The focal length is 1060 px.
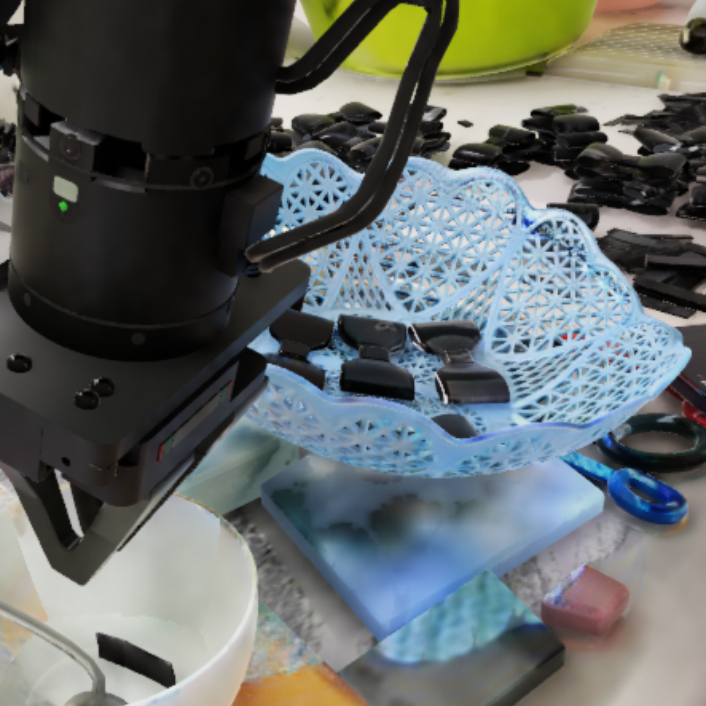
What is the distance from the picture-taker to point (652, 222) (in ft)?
2.414

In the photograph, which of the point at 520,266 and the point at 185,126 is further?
the point at 520,266

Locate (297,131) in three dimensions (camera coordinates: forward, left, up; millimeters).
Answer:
(837, 45, 175)

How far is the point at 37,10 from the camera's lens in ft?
0.684

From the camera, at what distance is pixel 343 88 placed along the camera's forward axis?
1.051 m

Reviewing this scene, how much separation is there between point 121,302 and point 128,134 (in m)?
0.041

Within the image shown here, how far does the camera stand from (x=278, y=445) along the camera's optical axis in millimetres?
460

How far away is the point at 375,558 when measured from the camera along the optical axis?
0.411 m

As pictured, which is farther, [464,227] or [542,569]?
[464,227]

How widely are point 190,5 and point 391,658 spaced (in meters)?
0.243

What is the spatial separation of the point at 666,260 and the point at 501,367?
177mm

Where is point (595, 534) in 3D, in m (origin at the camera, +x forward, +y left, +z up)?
(0.443, -0.099, -0.075)

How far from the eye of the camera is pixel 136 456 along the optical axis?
0.776ft

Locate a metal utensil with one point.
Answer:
(104, 702)

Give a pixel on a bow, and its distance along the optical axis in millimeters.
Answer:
(375, 360), 510 millimeters

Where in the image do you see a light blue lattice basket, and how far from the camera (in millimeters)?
[526, 447], 389 millimeters

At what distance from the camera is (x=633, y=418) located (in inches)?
19.82

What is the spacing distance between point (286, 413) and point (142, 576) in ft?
0.258

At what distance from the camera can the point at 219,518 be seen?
0.340 meters

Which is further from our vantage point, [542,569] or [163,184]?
[542,569]
